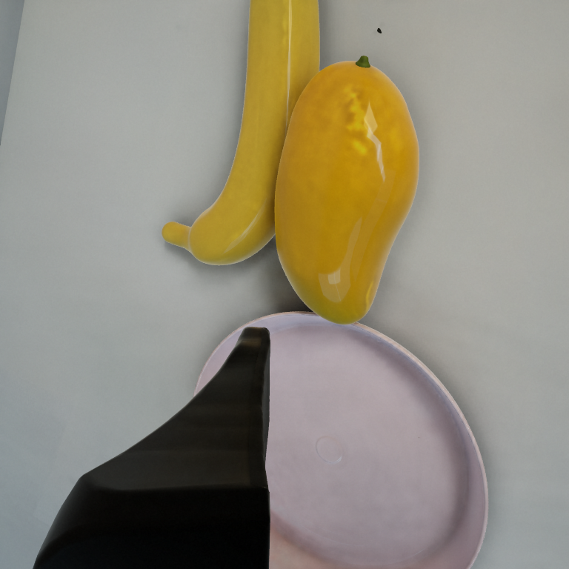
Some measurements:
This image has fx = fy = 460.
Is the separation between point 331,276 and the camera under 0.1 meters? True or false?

False

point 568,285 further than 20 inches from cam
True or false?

False

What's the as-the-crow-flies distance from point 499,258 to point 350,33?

137 millimeters

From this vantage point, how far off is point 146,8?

291 millimeters

